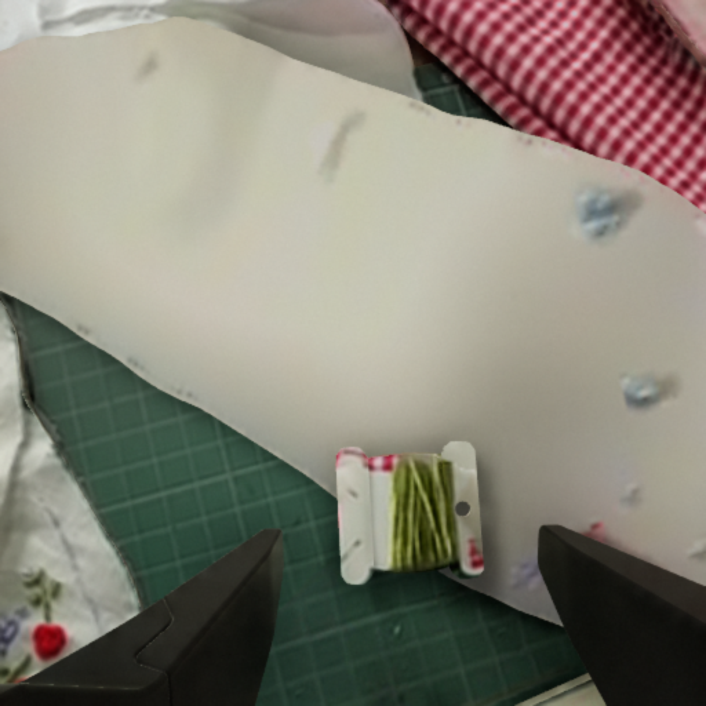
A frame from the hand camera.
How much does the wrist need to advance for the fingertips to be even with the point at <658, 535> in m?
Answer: Approximately 0.024 m
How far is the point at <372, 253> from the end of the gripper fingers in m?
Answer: Approximately 0.082 m
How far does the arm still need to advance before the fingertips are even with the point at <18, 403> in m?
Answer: Approximately 0.033 m
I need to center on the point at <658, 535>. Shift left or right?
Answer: Right
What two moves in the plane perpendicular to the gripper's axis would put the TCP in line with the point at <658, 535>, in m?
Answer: Right by 0.074 m / down by 0.010 m
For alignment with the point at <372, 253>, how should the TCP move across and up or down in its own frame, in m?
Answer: Left by 0.007 m / up by 0.070 m
